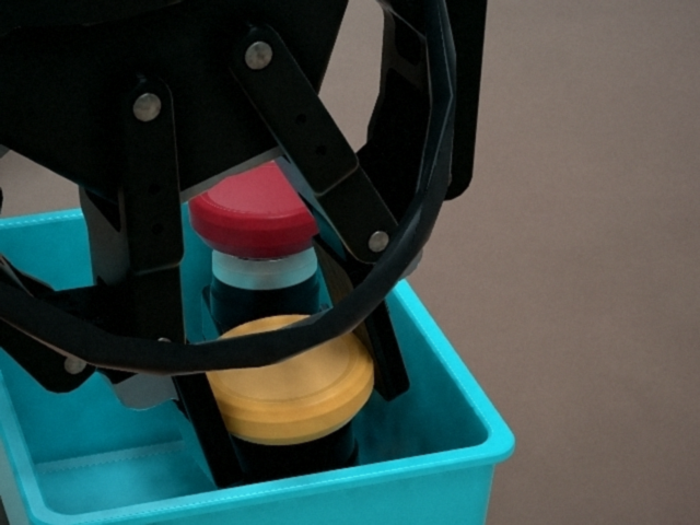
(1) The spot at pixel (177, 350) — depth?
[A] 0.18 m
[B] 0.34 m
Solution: [B]
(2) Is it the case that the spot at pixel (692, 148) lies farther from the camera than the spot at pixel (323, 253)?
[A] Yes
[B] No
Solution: [A]
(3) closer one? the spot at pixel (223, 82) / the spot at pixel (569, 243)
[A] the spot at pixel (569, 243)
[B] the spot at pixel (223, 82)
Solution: [B]
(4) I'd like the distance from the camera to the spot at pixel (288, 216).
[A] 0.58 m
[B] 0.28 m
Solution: [A]
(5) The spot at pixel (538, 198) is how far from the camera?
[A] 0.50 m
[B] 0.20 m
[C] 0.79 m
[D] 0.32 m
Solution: [C]
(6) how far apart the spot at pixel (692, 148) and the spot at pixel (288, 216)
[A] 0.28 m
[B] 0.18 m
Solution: [A]
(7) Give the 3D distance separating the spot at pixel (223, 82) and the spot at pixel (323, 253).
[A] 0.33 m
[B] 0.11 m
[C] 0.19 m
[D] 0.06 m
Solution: [D]
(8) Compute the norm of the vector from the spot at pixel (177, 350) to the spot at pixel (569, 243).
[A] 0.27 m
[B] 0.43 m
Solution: [B]
